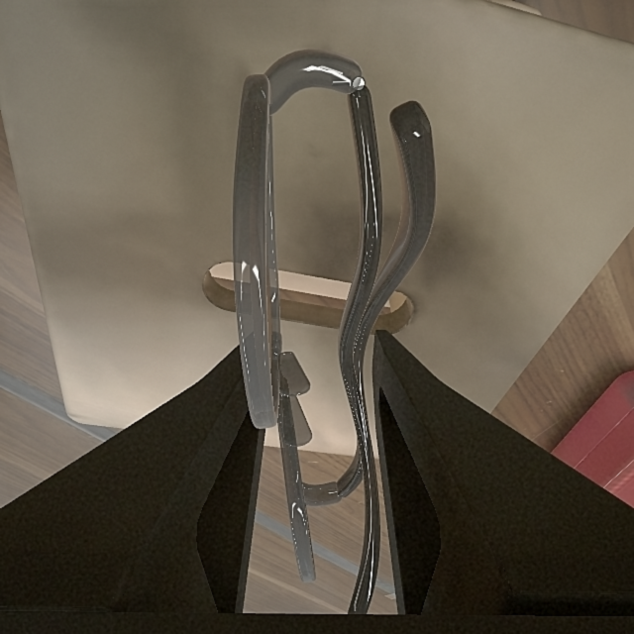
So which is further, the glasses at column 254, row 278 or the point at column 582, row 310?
the point at column 582, row 310
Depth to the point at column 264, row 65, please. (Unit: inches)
3.5 inches
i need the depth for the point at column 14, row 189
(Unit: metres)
0.223 metres
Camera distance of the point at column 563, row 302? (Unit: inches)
5.1 inches
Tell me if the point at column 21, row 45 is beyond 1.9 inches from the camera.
yes
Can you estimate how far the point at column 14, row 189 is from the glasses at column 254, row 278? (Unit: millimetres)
228 millimetres
